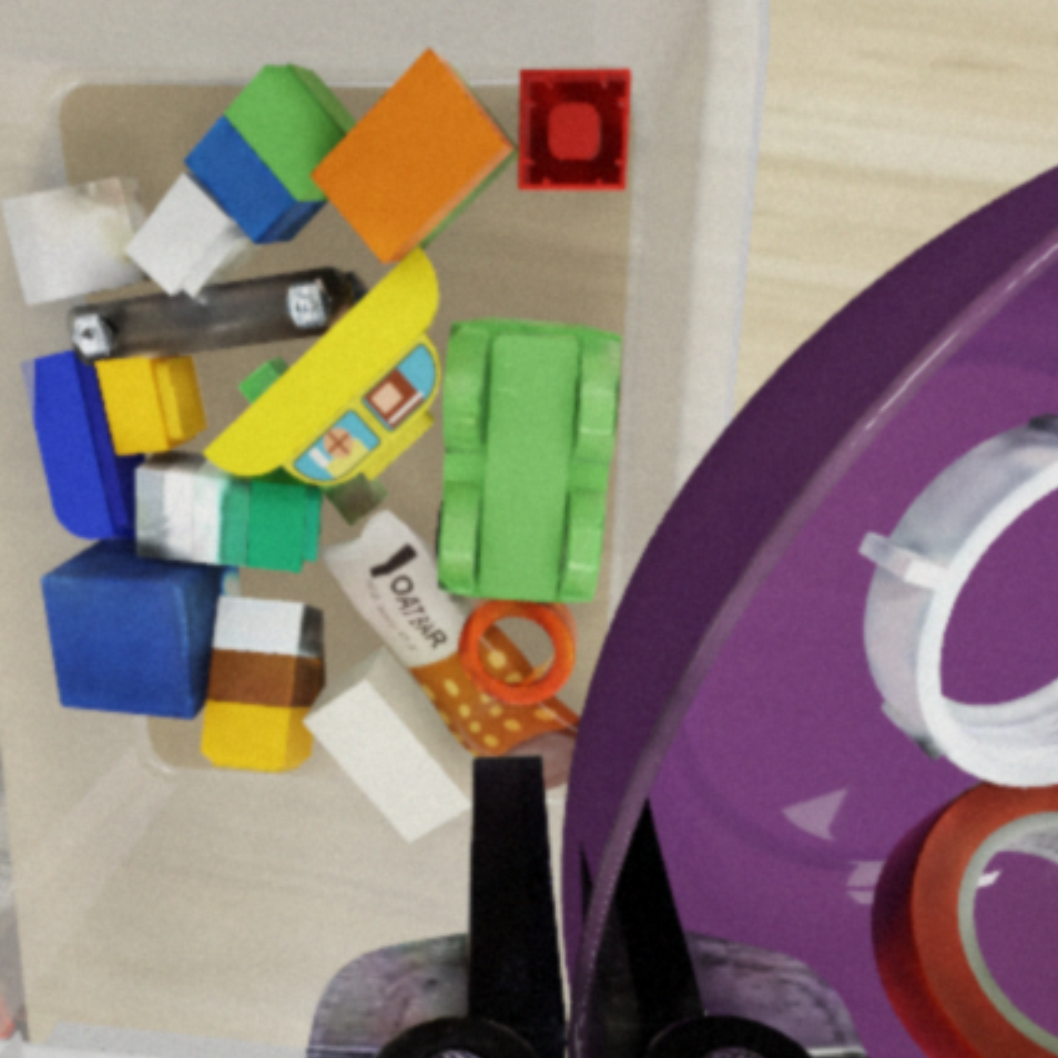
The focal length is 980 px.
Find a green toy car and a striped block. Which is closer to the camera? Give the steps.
Green toy car: at (514, 426), depth ≈ 32.1 cm
Striped block: at (270, 695), depth ≈ 35.6 cm
Comparison: 32.1 < 35.6
Answer: green toy car
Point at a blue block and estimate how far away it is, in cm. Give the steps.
Pixel: (113, 648)
Edge pixels: (47, 619), (213, 635)
Apparent span = √((213 − 47)² + (635 − 619)²) = 167 px
Actual span ≈ 5.6 cm
Depth = focal length × actual span ÷ apparent span = 980 × 5.6 ÷ 167 = 32.9 cm
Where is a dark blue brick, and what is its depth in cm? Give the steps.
Pixel: (63, 426)
Edge pixels: (69, 351), (111, 540)
Apparent span = √((111 − 69)² + (540 − 351)²) = 194 px
Actual span ≈ 6.5 cm
Depth = focal length × actual span ÷ apparent span = 980 × 6.5 ÷ 194 = 32.8 cm
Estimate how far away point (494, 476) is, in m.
0.329
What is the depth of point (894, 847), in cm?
16.7
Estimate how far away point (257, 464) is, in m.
0.313
